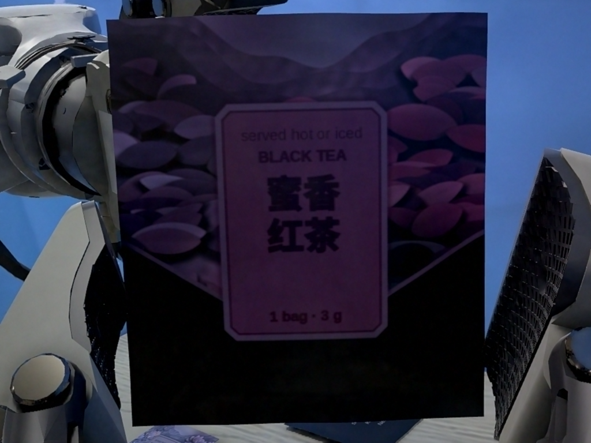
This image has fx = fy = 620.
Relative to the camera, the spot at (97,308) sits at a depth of 4.4 inches.
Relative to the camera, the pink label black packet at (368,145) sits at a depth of 5.1 inches.
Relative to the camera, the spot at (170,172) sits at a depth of 5.1 inches.
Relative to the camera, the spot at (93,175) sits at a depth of 9.9 inches.
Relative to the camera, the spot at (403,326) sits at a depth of 5.4 inches.
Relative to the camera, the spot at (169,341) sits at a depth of 5.4 inches.
